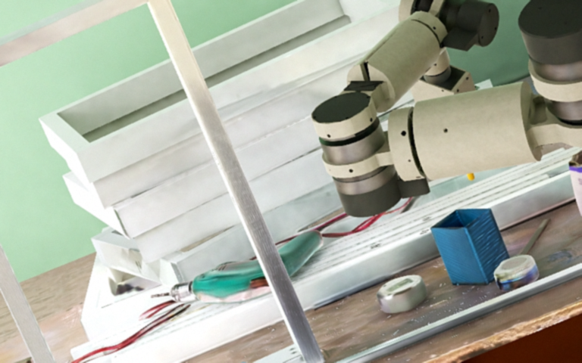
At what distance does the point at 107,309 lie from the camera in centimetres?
351.4

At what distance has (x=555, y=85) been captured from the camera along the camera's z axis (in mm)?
2575

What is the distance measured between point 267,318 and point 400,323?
271 mm

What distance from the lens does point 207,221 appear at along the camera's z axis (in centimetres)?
347.3

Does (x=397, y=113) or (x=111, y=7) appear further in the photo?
(x=111, y=7)

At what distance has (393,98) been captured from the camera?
2757 millimetres

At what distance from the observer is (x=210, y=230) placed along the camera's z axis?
3.48 metres

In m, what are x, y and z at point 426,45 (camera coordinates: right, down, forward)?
(0.169, -0.169, 2.803)

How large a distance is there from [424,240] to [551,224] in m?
0.19

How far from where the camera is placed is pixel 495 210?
3287 mm

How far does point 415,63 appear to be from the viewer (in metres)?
2.78

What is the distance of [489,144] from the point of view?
2.65m

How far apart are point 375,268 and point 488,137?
26.67 inches

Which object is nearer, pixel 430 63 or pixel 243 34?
pixel 430 63

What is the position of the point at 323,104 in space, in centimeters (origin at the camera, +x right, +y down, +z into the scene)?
(3.9, -9.4, 274.5)

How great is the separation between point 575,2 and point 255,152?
1.00 meters

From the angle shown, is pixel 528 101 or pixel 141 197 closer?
pixel 528 101
